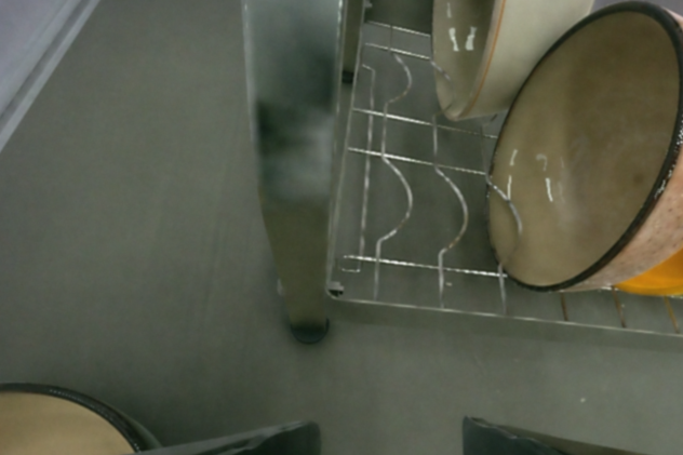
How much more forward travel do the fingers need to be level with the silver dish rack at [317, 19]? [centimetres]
~1.2 centimetres
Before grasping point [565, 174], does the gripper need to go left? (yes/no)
No
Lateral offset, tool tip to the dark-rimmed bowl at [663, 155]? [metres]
0.141 metres to the right
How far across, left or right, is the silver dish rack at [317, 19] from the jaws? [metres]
0.013 metres to the left
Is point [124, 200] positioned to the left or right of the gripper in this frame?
Left
